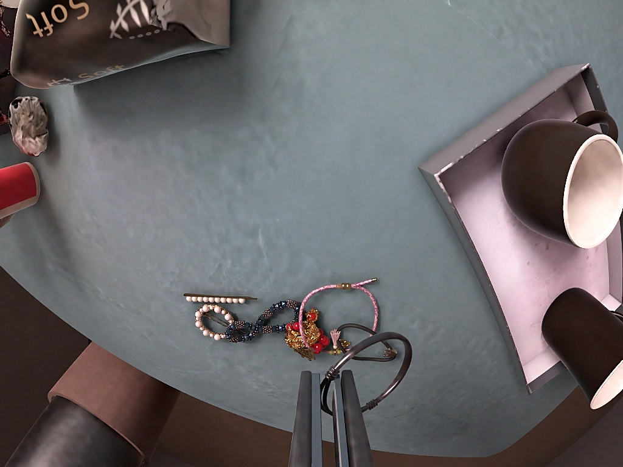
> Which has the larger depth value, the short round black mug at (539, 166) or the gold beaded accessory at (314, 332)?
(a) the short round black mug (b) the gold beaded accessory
b
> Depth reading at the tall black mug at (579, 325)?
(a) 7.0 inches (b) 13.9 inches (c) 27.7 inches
a
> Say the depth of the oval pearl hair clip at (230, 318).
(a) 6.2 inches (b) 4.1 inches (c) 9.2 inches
c
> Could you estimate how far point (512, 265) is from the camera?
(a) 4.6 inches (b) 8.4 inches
b
